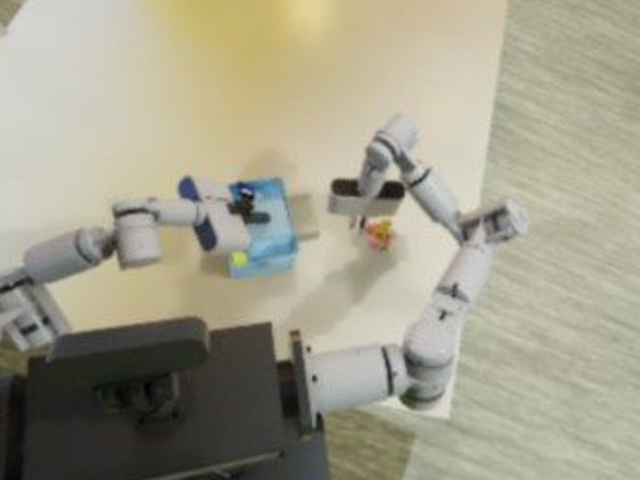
**Question:** Find the real distance, not the image one, between the spot at pixel [255, 351] and the blue desk organizer located at [297, 216].
**Answer:** 56.0 cm

**Question:** Depth estimate for the blue desk organizer located at [297, 216], please.
**Answer:** 131.5 cm

**Question:** Please estimate how far the spot at pixel [374, 207] lies from the spot at pixel [373, 363].
**Answer:** 43.4 cm

**Question:** which one closer to camera, the spot at pixel [255, 351] or the spot at pixel [230, 236]?
**Answer:** the spot at pixel [255, 351]

**Question:** Range to the spot at pixel [64, 452]?
**Answer:** 74.0 cm

**Question:** Report the depth value at the spot at pixel [374, 207].
**Answer:** 118.9 cm

